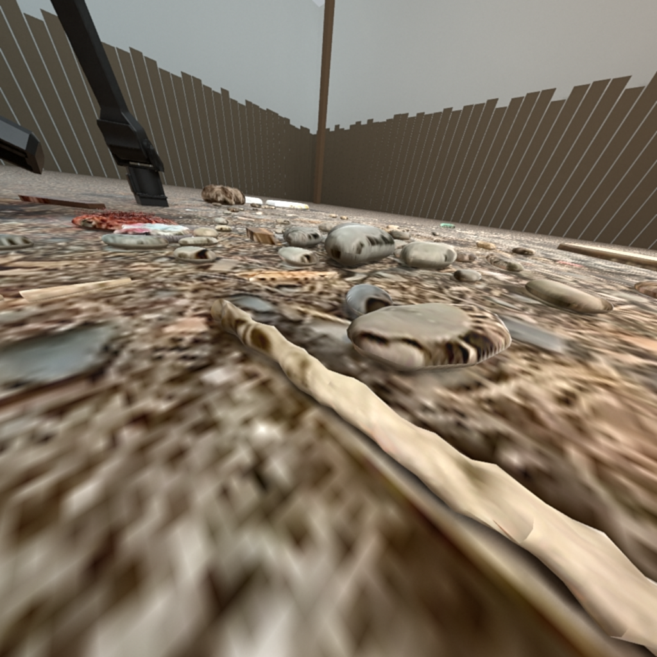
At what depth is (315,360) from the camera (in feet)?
0.243

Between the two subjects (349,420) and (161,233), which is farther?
(161,233)

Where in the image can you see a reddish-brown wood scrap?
(54,202)

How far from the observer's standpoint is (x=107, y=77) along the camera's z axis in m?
0.394

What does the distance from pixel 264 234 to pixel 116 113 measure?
1.670 feet

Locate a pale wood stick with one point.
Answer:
(587, 577)

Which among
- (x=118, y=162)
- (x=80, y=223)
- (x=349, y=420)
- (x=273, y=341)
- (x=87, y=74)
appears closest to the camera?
(x=349, y=420)

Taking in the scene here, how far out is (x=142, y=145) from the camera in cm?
46.7

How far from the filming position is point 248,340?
0.286ft

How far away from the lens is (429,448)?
0.166 ft

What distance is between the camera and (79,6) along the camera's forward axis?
34.0cm

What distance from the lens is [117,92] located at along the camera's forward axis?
416 millimetres

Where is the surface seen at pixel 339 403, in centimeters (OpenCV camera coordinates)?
(0.4, 2.4, 6.3)

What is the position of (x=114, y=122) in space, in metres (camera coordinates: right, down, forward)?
(-0.467, -0.449, 0.427)

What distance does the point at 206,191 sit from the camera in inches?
33.17

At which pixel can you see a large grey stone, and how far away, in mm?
[366, 243], 219 mm

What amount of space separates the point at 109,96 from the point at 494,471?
809mm

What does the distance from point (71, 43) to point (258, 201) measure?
1.049 m

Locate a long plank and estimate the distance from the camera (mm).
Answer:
(618, 258), 649 mm

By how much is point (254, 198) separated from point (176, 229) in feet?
4.390

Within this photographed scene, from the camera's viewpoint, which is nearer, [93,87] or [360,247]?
[360,247]
